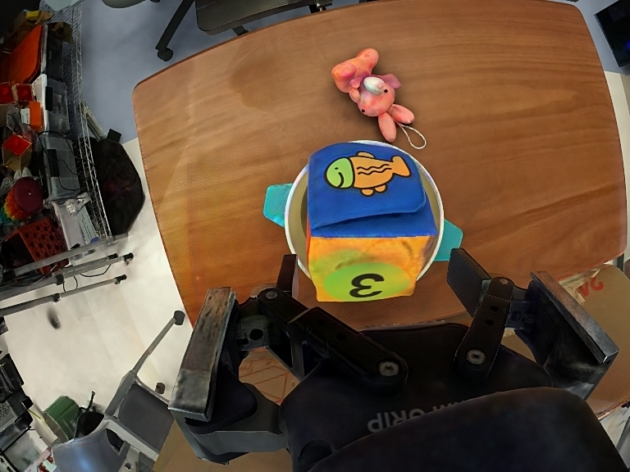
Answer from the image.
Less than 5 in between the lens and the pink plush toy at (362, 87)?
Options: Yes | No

No

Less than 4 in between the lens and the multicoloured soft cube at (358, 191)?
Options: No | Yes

No

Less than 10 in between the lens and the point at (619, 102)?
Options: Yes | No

No

